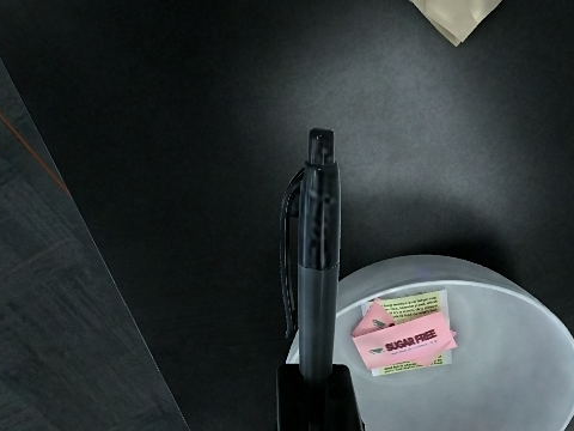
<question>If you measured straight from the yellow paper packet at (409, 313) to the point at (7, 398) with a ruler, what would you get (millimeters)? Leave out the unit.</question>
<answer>1871</answer>
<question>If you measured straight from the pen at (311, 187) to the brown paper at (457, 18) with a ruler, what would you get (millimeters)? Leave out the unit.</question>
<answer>179</answer>
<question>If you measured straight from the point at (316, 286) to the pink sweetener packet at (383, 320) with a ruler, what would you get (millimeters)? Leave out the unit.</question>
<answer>219</answer>
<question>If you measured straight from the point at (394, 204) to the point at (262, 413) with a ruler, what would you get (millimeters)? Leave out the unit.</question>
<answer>195</answer>
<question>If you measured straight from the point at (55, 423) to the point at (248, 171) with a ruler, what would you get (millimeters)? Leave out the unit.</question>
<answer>1894</answer>
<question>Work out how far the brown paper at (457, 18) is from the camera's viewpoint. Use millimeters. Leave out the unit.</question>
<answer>247</answer>
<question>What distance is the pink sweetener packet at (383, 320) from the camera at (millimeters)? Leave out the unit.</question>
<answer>328</answer>
